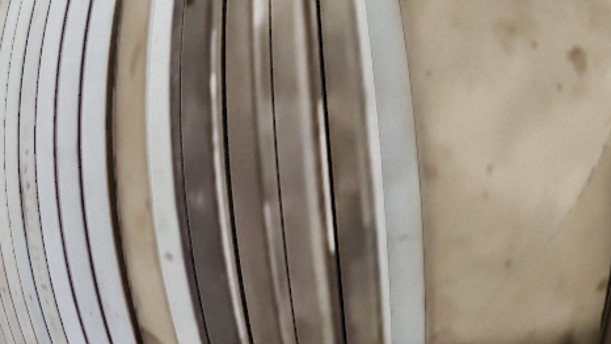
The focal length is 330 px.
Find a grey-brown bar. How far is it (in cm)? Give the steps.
Location: (352, 78)
Opposite edges: (331, 170), (382, 166)
Size in the image = sqrt((382 - 331)**2 + (170 - 166)**2) = 51 px
True size ~ 2.2 cm
Distance from the camera = focal length * true size / size in the image = 330 * 2.2 / 51 = 14.2 cm
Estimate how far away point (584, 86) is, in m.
0.15
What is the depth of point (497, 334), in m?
0.15
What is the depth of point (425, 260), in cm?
15.4
